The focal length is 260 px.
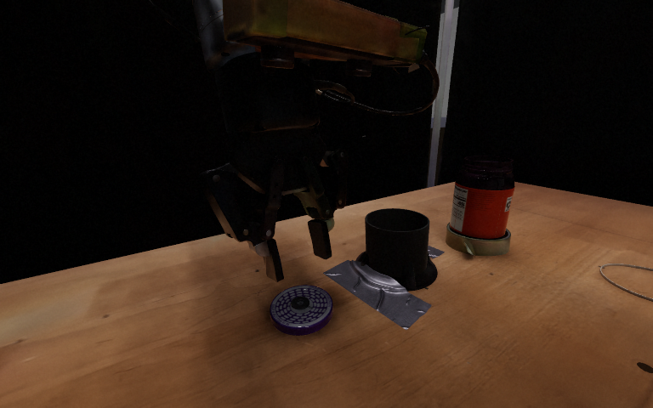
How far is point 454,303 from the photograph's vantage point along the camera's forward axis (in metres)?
0.273

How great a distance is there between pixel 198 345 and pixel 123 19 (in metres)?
0.608

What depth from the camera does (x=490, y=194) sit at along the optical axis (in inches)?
13.18

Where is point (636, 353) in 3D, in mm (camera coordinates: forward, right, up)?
(212, 255, -123)

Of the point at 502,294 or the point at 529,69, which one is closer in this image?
the point at 502,294

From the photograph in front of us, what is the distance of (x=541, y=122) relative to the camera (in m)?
0.702

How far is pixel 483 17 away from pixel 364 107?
79.4 centimetres

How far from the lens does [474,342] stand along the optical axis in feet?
0.743

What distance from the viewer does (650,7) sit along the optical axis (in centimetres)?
52.8

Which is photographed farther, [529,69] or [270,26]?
[529,69]

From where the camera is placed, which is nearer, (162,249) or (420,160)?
(162,249)

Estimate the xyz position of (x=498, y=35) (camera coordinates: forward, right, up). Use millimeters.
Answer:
(778, 519, 509)

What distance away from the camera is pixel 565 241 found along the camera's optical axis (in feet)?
1.287

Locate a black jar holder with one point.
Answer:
(410, 269)

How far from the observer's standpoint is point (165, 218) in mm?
643

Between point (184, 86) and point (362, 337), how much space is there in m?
0.616

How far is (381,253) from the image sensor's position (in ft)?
1.000

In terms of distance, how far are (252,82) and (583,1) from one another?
0.876 meters

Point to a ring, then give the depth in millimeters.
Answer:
(479, 246), 354 millimeters
